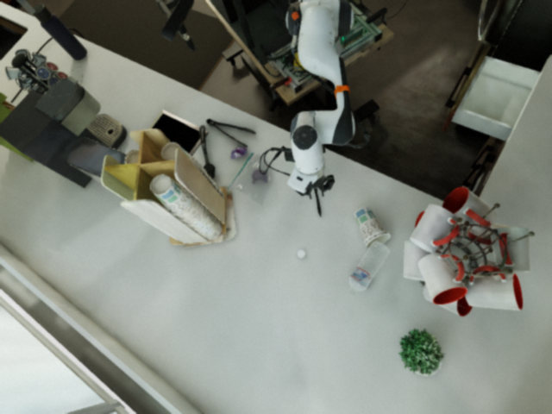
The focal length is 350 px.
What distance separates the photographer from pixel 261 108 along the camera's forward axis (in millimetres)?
2557

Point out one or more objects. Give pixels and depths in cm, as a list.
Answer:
- mug [448, 292]: 92.9 cm
- drawer [480, 97]: 150.6 cm
- small potted plant [416, 352]: 102.8 cm
- wooden cup dispenser [137, 197]: 92.6 cm

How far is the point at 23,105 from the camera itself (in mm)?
1314

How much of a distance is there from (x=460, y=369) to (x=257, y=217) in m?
0.825

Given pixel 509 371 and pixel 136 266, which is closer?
pixel 509 371

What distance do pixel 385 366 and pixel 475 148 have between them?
164.0cm

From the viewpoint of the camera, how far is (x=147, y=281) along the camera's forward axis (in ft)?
4.383

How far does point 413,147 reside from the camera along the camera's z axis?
2248 millimetres

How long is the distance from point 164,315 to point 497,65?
1.676 m

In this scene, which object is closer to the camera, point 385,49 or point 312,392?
point 312,392

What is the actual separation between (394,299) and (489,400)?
37.3cm

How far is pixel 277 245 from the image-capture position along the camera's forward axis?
1294 millimetres

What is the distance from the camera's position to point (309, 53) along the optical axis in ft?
3.350

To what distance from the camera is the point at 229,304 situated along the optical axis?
1251 mm

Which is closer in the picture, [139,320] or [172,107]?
[139,320]

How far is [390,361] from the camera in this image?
1102 millimetres

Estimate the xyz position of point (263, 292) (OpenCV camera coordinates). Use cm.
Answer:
(-4.4, 30.5, 124.4)

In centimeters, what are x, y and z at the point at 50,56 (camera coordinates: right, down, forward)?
(-120.0, -80.1, 186.3)
